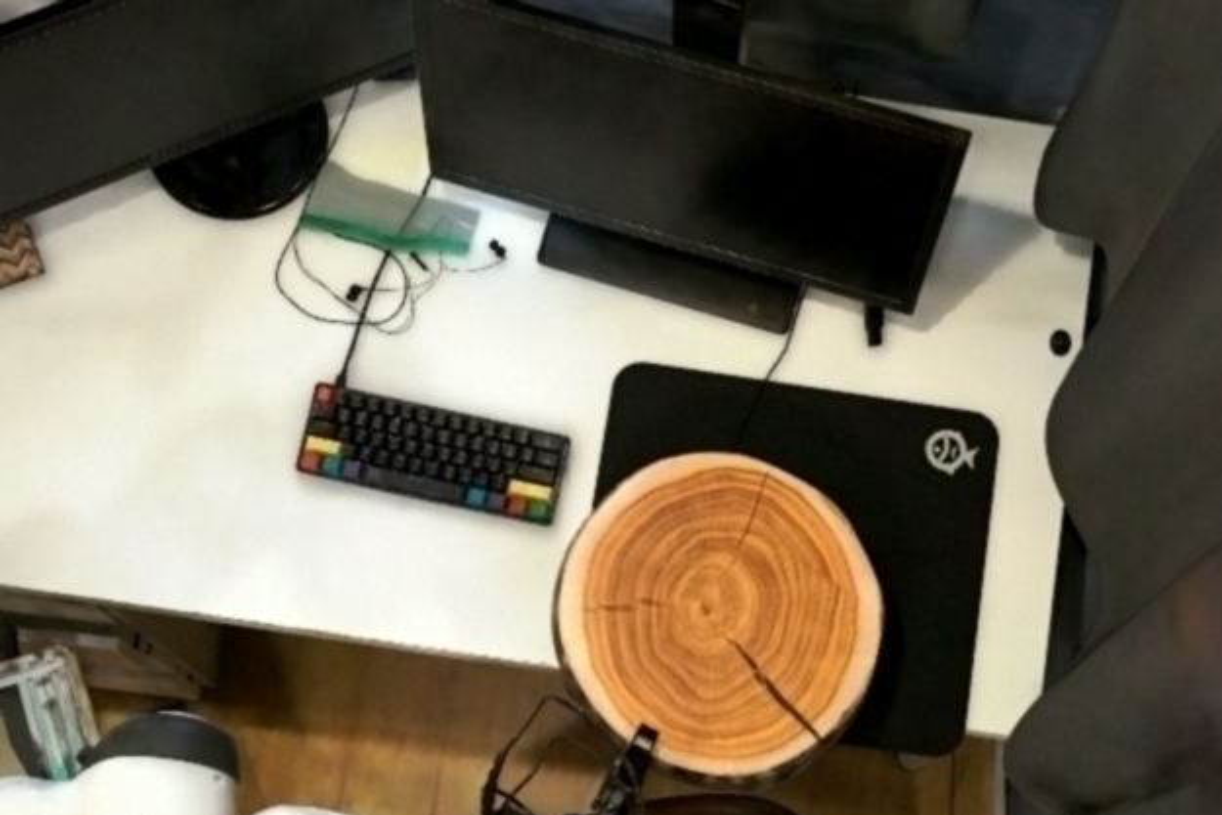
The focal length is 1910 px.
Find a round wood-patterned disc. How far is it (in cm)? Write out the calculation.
Location: (783, 599)
Edges: (578, 529), (859, 710)
Size in the image = √((859 − 578)² + (710 − 529)²) = 334 px
Physical size ≈ 34.9 cm
Distance from the camera = focal length × physical size ÷ size in the image = 1910 × 34.9 ÷ 334 = 199.6 cm
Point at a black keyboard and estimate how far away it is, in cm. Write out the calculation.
Location: (429, 444)
Edges: (305, 426), (560, 482)
Size in the image = √((560 − 305)² + (482 − 426)²) = 261 px
Physical size ≈ 29.4 cm
Distance from the camera = focal length × physical size ÷ size in the image = 1910 × 29.4 ÷ 261 = 215.1 cm
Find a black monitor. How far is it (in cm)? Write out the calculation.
Location: (706, 131)
Edges: (416, 66), (944, 220)
Size in the image = √((944 − 416)² + (220 − 66)²) = 550 px
Physical size ≈ 57.0 cm
Distance from the camera = focal length × physical size ÷ size in the image = 1910 × 57.0 ÷ 550 = 197.9 cm
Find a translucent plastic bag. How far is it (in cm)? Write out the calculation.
Location: (425, 215)
Edges: (313, 192), (468, 244)
Size in the image = √((468 − 313)² + (244 − 192)²) = 163 px
Physical size ≈ 19.4 cm
Distance from the camera = focal length × physical size ÷ size in the image = 1910 × 19.4 ÷ 163 = 227.3 cm
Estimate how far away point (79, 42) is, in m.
1.863
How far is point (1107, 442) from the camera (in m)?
1.894
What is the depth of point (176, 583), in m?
2.138
